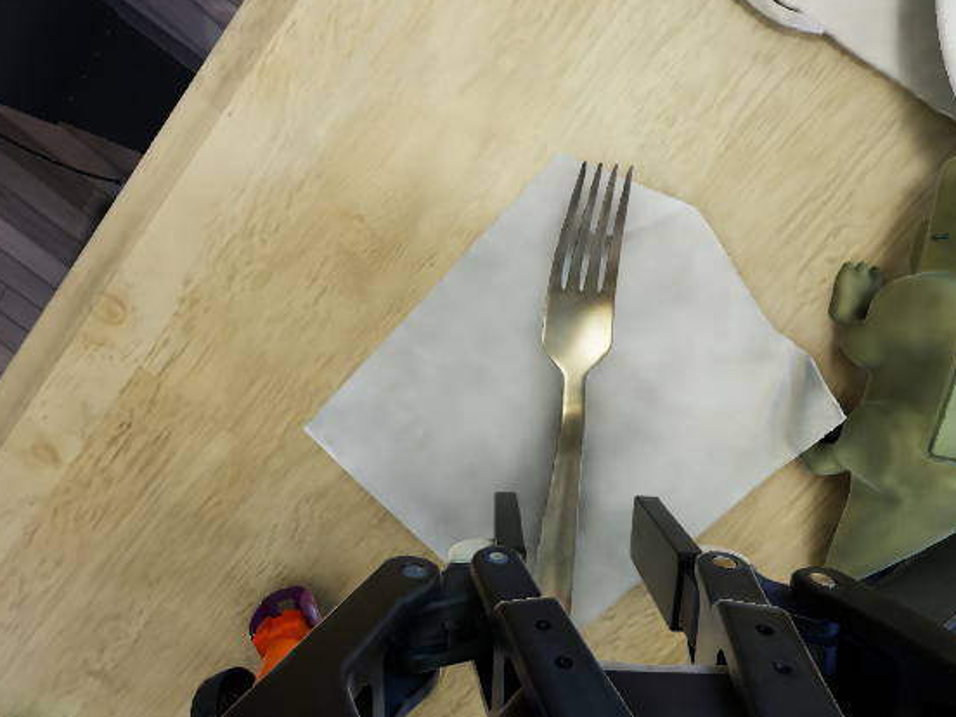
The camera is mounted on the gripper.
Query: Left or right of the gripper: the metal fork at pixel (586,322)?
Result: right
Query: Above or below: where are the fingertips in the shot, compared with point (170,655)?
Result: above
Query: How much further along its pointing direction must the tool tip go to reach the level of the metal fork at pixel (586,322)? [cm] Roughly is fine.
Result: 5
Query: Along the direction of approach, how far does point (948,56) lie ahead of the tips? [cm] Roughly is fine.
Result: 3
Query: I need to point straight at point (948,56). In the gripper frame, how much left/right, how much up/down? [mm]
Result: 118 to the right and 145 up
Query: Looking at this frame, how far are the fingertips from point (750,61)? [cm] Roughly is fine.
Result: 17
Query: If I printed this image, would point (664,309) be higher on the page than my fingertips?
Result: yes
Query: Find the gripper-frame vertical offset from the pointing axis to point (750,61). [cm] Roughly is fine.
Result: 15 up
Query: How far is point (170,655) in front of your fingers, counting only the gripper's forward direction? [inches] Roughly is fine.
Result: 2
